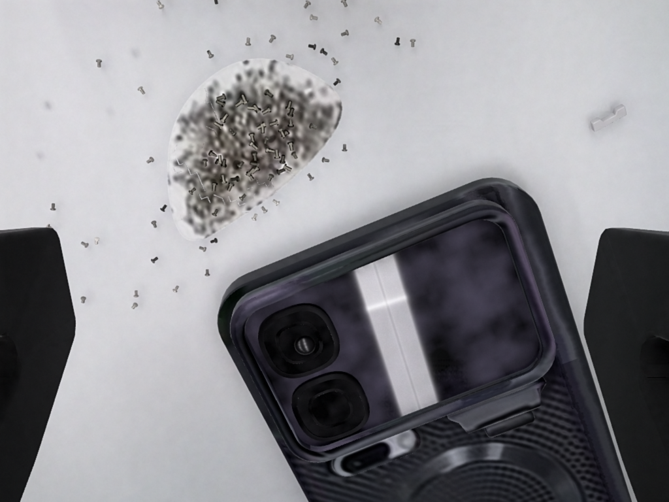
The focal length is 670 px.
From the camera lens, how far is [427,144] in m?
0.154

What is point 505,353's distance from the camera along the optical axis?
15.9 centimetres

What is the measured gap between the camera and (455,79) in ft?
0.491

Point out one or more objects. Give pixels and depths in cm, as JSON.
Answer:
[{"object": "black phone case", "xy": [343, 365], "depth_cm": 15.8}]

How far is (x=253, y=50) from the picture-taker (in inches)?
5.72

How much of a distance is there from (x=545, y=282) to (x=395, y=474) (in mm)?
63

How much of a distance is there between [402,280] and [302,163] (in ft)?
0.115

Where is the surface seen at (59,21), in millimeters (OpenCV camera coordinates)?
(-58, -48, 141)

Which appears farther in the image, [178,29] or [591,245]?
[591,245]

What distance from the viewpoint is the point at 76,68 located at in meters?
0.145

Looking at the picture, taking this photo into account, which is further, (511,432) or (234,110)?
(511,432)

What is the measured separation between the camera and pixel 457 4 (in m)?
0.144

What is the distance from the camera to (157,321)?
0.166 meters

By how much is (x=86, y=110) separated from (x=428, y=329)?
91 mm

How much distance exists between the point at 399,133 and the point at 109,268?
0.076 m

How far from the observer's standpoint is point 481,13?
14.5cm

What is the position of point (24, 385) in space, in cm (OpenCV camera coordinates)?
(-3.2, 1.4, 6.9)
